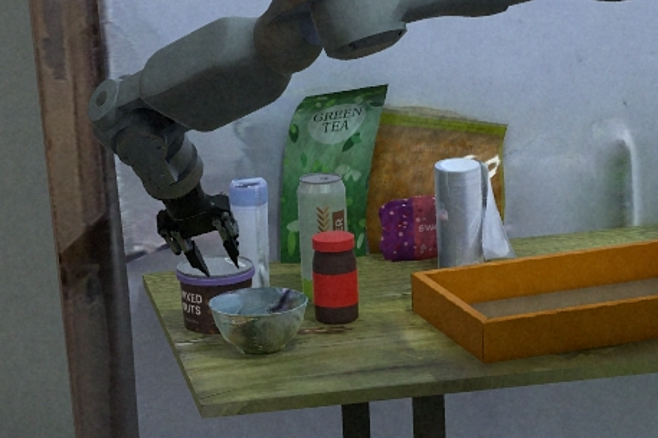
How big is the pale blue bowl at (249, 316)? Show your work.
Actual size ≈ 10.9 cm
Edges: (214, 320), (302, 320)
Apparent size = 302 − 214 = 88 px
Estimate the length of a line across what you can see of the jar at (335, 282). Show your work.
Actual size ≈ 9.6 cm
Edges: (335, 252), (335, 325)
Apparent size = 325 − 252 = 73 px
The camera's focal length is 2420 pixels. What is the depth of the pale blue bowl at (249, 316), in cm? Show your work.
Depth = focal length × actual size / apparent size = 2420 × 10.9 / 88 = 299.8 cm
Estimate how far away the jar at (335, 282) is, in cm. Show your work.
Depth = focal length × actual size / apparent size = 2420 × 9.6 / 73 = 318.2 cm
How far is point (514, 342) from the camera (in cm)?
292.3
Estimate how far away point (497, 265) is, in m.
3.151
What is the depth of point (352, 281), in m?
3.104
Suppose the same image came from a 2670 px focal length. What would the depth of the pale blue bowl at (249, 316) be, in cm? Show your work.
Depth = focal length × actual size / apparent size = 2670 × 10.9 / 88 = 330.7 cm
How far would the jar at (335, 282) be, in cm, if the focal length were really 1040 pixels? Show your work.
Depth = focal length × actual size / apparent size = 1040 × 9.6 / 73 = 136.8 cm
